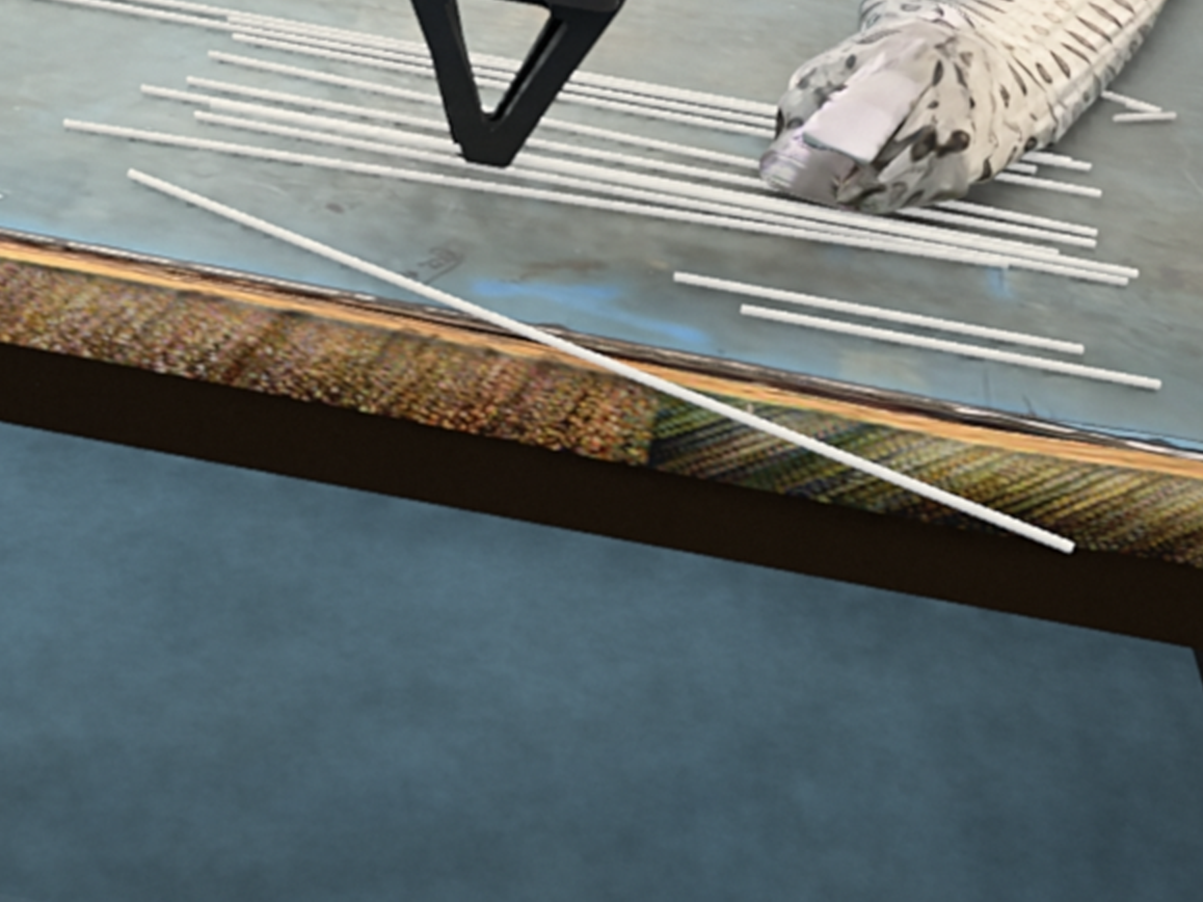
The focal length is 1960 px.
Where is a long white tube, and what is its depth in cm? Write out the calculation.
Position in the image: (756, 421)
Edge pixels: (129, 172), (1071, 548)
Span in the image = √((1071 - 129)² + (548 - 172)²) = 1014 px
Real span ≈ 29.7 cm
Depth = focal length × real span / span in the image = 1960 × 29.7 / 1014 = 57.4 cm
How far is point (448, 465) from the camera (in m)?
0.577
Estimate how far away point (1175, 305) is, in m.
0.627
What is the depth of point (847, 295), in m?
0.604
